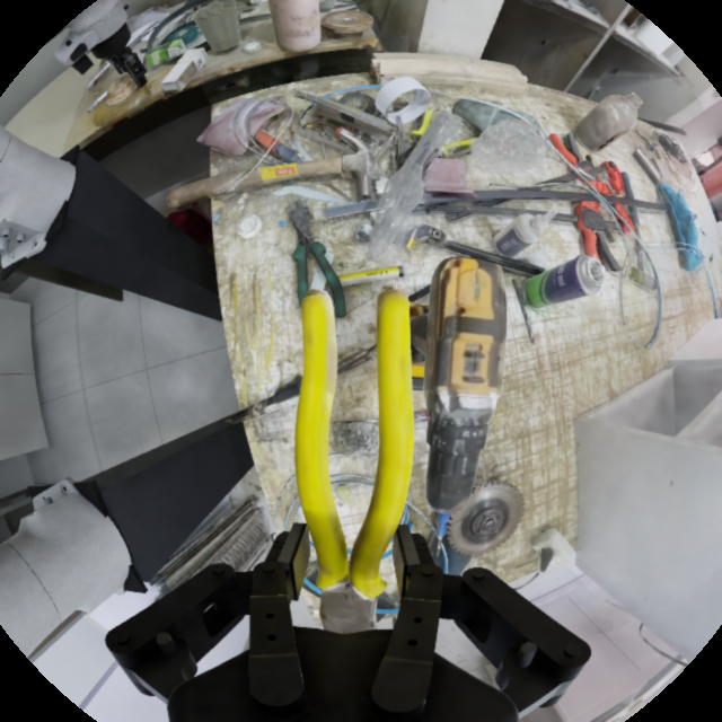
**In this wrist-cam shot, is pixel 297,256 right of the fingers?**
Nope.

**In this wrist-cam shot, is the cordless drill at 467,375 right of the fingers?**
Yep.

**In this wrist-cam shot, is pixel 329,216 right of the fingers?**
Nope.

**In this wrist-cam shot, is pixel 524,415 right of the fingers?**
Yep.

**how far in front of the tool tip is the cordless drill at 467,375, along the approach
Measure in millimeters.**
69 mm ahead.

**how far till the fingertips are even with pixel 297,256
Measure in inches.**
Pixel 297,256: 10.0 in.

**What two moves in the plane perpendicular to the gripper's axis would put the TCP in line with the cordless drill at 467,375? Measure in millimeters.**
It's 78 mm right and 81 mm up.

